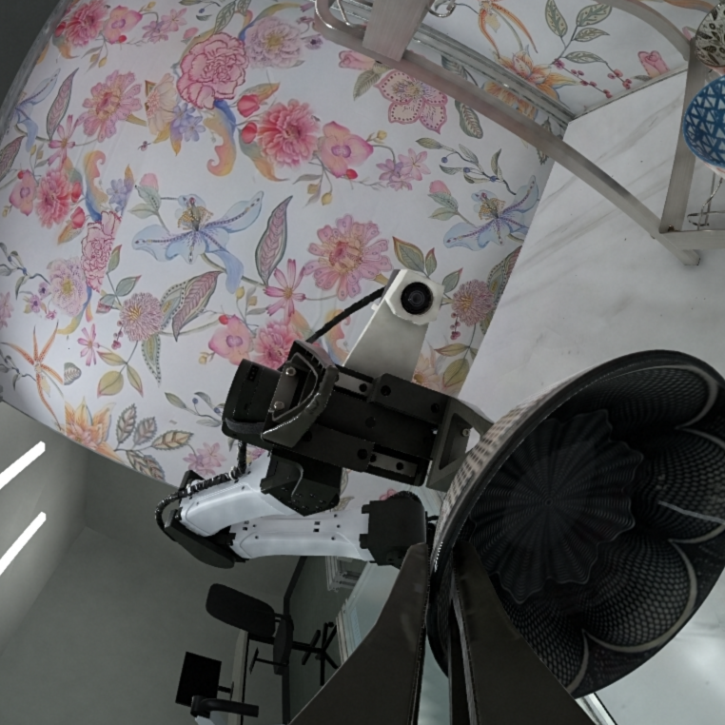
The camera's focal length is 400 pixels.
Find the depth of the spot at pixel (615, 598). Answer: 11.3 cm
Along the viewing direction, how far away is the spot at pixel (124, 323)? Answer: 69.9 cm
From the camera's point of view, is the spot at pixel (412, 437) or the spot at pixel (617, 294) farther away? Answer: The spot at pixel (617, 294)
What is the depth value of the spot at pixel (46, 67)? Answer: 52.5 cm
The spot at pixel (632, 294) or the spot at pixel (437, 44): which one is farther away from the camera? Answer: The spot at pixel (437, 44)
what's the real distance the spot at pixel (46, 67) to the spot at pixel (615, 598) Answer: 115.6 cm
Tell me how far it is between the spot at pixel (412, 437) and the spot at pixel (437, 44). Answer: 73.1 cm
